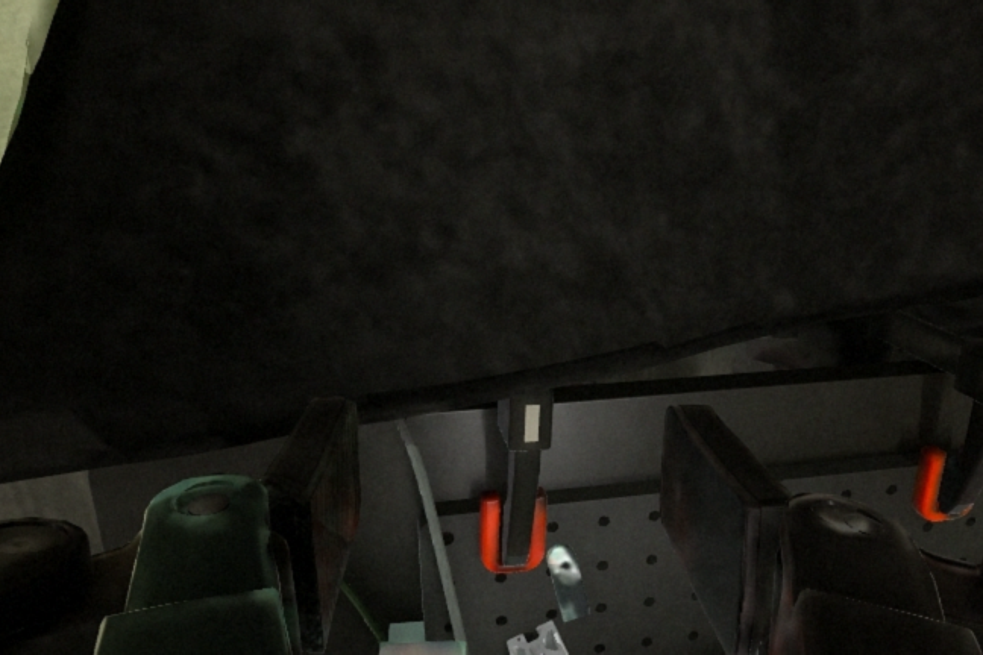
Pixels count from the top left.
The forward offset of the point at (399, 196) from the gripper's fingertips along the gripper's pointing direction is 0.095m.
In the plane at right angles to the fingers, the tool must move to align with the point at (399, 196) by 0.030m left and 0.042m up.
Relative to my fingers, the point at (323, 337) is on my left.
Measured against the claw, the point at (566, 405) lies right.
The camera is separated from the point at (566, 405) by 0.336m.
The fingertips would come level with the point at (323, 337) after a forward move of 0.096m.
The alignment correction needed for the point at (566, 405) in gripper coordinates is 0.032m right and 0.058m down.
